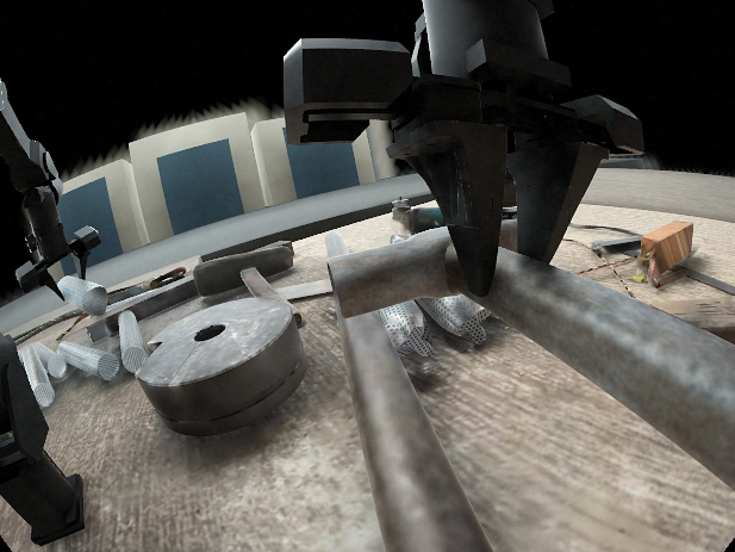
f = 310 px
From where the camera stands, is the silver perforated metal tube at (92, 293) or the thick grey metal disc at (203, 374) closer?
The thick grey metal disc
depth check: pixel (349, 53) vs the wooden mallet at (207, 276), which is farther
The wooden mallet at (207, 276)
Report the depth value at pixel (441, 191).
131 millimeters
